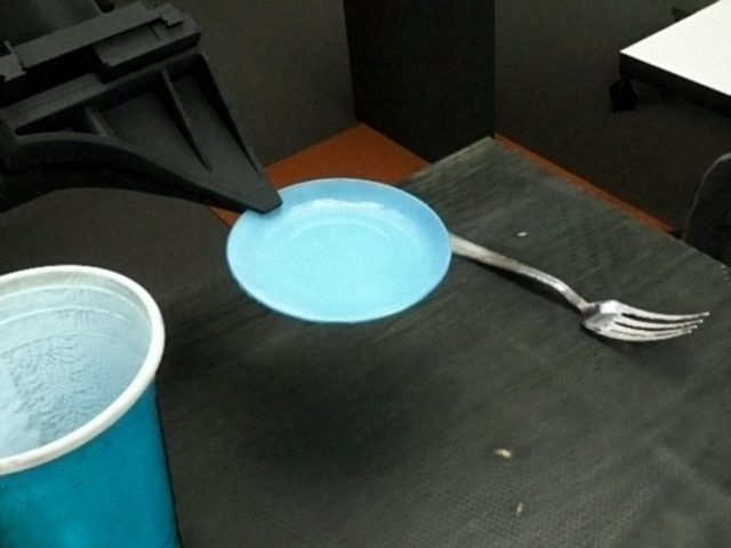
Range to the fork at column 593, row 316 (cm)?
It's roughly 48.2 cm from the lens.
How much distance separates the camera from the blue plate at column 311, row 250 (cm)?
Roughly 42.3 cm from the viewpoint.
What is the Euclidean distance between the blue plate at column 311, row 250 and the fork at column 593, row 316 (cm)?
I'd say 15.7 cm.
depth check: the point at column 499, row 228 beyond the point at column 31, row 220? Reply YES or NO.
NO.
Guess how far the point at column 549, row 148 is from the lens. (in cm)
About 198.9 cm from the camera.
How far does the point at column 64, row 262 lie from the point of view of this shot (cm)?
I'd estimate 182.5 cm.
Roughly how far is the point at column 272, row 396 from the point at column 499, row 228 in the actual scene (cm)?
~17.6 cm
